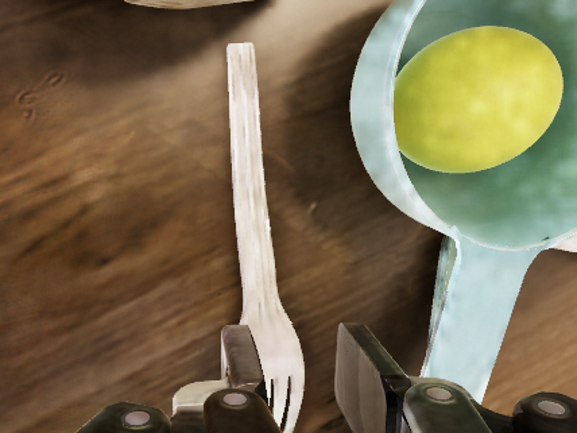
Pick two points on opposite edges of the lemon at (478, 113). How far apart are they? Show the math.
Real size ≈ 4.6 cm
Edge pixels: (478, 26), (478, 171)
Apparent size = 171 - 26 = 145 px
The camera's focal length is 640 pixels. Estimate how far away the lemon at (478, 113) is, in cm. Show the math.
Distance from the camera = focal length · real size / apparent size = 640 · 4.6 / 145 = 20.3 cm
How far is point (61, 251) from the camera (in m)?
0.221
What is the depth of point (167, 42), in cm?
21.7
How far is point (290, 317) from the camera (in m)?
0.244
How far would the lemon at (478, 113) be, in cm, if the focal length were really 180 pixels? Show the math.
Distance from the camera = focal length · real size / apparent size = 180 · 4.6 / 145 = 5.7 cm
